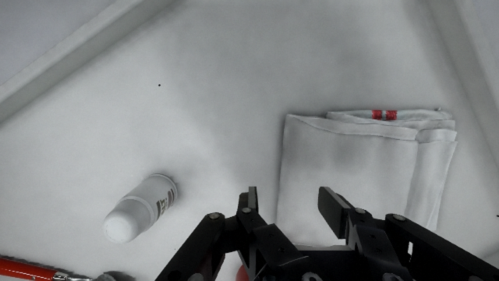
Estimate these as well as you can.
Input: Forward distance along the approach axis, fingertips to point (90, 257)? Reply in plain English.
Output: 5.8 centimetres ahead.
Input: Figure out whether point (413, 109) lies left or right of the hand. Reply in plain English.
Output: Confirmed: right.
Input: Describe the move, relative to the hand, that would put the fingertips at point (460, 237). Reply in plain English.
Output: Go 21.9 centimetres to the right, 7.8 centimetres down and 4.9 centimetres forward.
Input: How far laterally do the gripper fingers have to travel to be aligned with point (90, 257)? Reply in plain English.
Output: 22.8 centimetres to the left or so.
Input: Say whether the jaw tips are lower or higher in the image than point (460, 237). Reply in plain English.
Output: The jaw tips are higher in the image.
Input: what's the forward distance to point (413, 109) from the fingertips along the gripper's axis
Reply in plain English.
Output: Roughly 4.6 centimetres.
